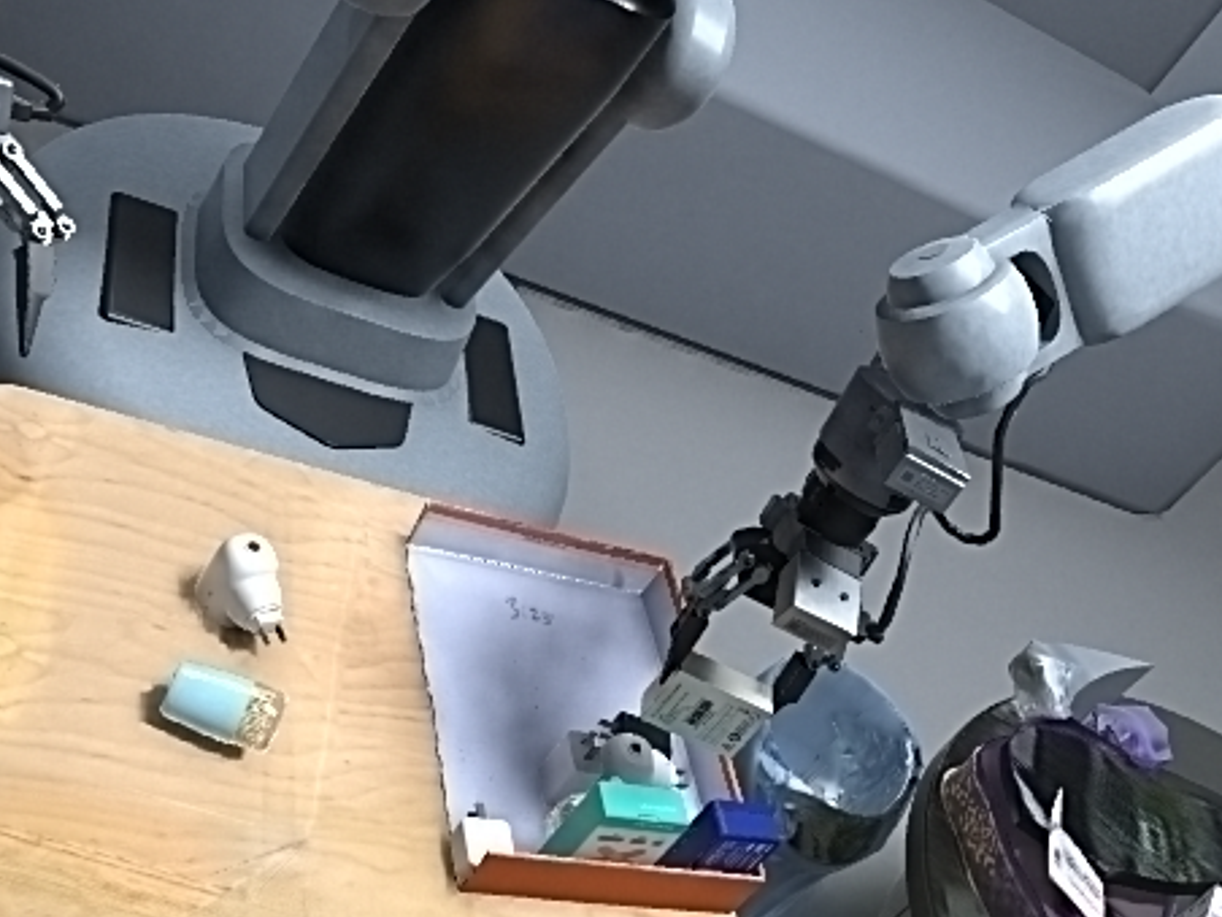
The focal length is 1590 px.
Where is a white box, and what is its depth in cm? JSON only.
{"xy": [706, 685], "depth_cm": 102.6}
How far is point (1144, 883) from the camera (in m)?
1.25
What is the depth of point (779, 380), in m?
2.40
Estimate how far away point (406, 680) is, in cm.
112.8
